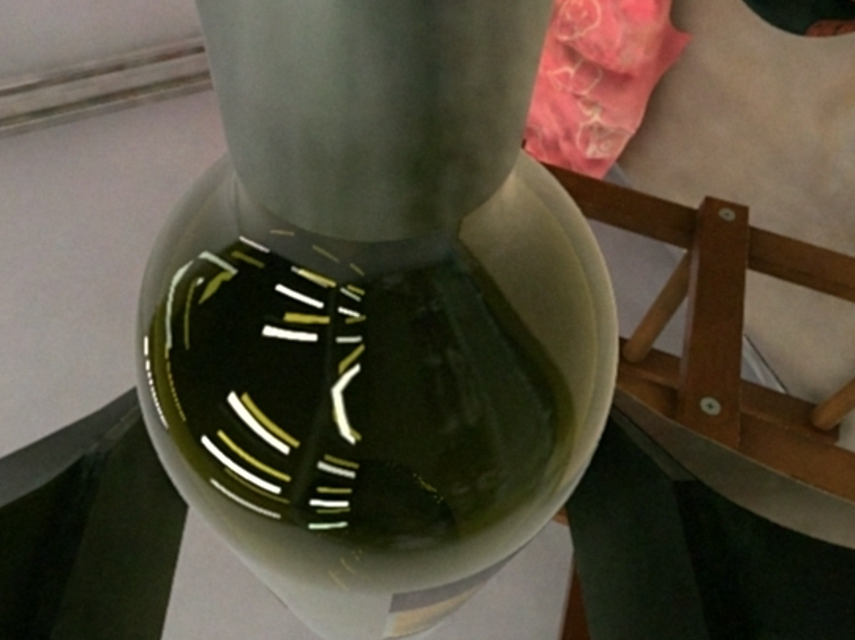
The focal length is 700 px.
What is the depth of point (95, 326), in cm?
47.0
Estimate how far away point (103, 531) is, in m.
0.095
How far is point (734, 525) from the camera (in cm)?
8.1
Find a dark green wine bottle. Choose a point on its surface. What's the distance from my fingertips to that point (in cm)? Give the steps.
Where the fingertips would meet: pixel (374, 350), depth ≈ 14.3 cm
Dark green wine bottle: pixel (335, 288), depth ≈ 7.0 cm
Ahead = object depth - fingertip depth = 7.0 - 14.3 = -7.3 cm
Right of the fingertips ≈ -0.7 cm
Down from the fingertips ≈ -0.6 cm
Total distance = sqrt(ahead^2 + right^2 + down^2) = sqrt((-7.3)^2 + (-0.7)^2 + (-0.6)^2) = 7.4 cm
